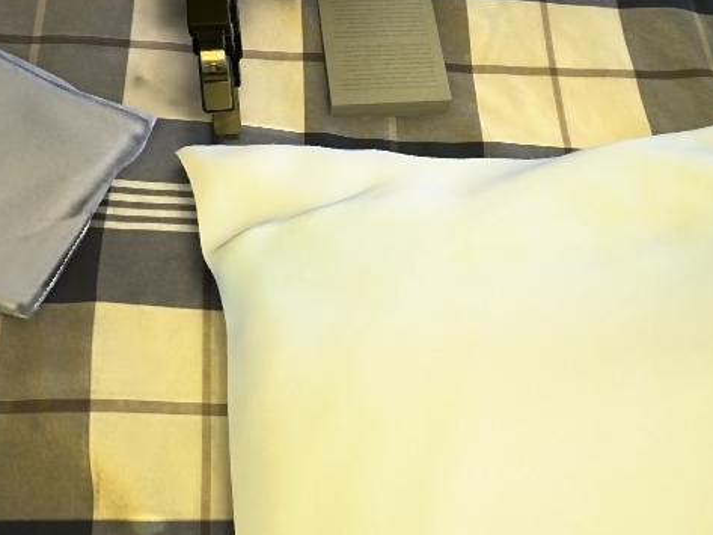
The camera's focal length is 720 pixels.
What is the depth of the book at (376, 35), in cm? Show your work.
Physical span ≈ 10.6 cm
Edges: (321, 43), (437, 28)
Span in pixels = sqrt((437 - 321)^2 + (43 - 28)^2) = 117 px
Depth = focal length * physical span / span in pixels = 720 * 10.6 / 117 = 65.2 cm
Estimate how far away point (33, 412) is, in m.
0.483
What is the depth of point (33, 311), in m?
0.510
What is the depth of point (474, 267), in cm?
48.7
